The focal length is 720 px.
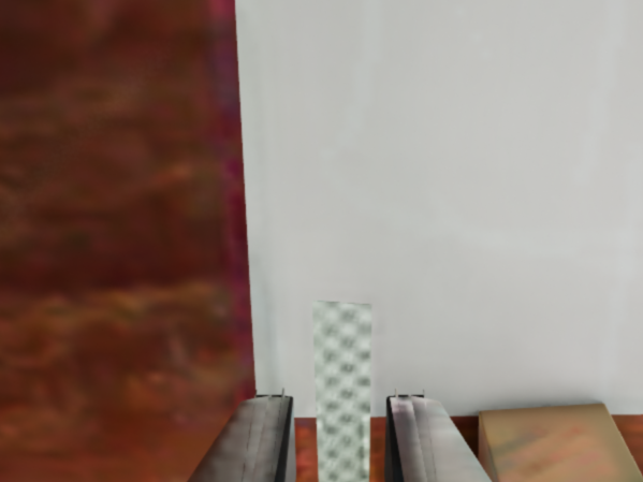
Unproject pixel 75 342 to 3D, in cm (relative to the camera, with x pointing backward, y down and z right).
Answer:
(-16.4, 2.3, -5.5)

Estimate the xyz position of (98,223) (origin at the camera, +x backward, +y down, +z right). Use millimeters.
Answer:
(-151, -4, -46)

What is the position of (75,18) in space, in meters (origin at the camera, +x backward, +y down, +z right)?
(-0.134, -0.041, -0.045)

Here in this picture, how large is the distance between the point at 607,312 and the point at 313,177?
0.235 ft

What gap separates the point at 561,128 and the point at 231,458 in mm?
87

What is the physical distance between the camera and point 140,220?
151 mm

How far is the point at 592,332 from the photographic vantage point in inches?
6.30

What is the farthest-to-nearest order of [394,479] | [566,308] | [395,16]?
[566,308] > [395,16] > [394,479]

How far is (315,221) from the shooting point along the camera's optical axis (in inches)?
5.90

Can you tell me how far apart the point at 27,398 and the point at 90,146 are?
0.066 metres

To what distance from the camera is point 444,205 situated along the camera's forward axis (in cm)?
14.8

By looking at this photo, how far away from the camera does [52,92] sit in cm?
14.0

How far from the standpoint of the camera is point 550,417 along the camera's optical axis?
0.165m

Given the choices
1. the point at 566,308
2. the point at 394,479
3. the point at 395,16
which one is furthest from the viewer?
the point at 566,308

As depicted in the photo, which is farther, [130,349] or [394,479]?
[130,349]

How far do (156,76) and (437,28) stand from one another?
54 millimetres

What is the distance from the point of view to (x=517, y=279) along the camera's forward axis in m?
0.155

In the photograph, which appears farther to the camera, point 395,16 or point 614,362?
point 614,362

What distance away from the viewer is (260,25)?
13.3cm

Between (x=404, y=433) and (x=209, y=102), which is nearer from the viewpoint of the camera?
(x=404, y=433)

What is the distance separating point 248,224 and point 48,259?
44mm

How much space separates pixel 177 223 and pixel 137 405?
0.049 metres

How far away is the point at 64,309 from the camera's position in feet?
0.527
